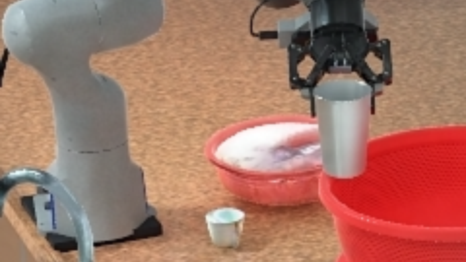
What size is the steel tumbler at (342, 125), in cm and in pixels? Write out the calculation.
Actual span: about 13.7 cm
Edges: (342, 79), (342, 178)
Apparent span = 178 - 79 = 99 px
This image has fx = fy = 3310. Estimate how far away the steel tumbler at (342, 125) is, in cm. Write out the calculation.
Distance from the camera = focal length * actual span / apparent span = 3310 * 13.7 / 99 = 458.1 cm
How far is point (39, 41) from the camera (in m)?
4.88
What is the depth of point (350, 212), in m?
4.50
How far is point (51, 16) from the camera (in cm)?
488.2
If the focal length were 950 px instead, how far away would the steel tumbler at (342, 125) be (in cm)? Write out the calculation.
Distance from the camera = focal length * actual span / apparent span = 950 * 13.7 / 99 = 131.5 cm
